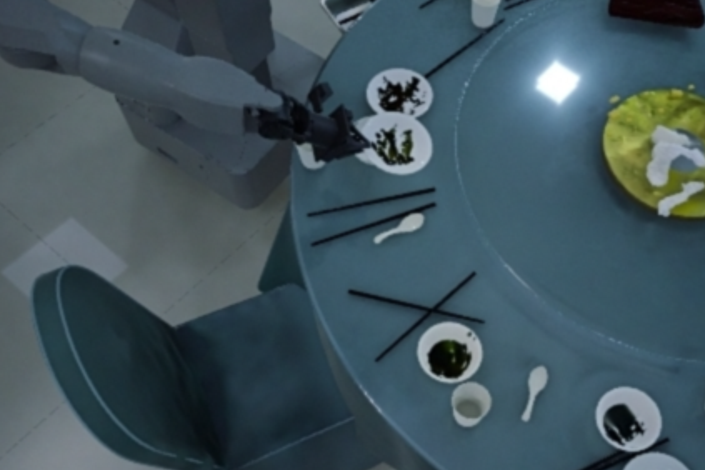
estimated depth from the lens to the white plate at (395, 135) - 1.54 m.
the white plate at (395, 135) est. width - 0.12 m.
